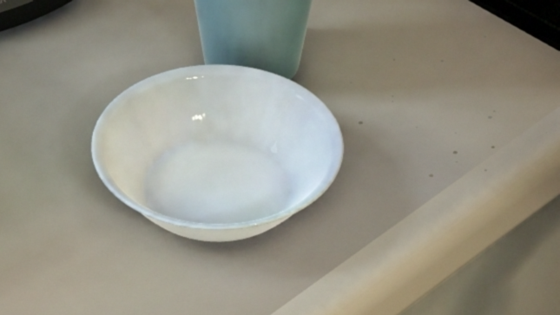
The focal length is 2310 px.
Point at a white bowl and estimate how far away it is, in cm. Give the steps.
Location: (273, 147)
Opposite edges: (92, 152), (342, 152)
Span in pixels = 342 - 92 = 250 px
Real span ≈ 13.5 cm
Distance from the camera = focal length * real span / span in pixels = 2310 * 13.5 / 250 = 124.7 cm
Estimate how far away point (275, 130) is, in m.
1.294
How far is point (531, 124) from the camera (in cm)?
132.2
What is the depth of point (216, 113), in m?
1.303
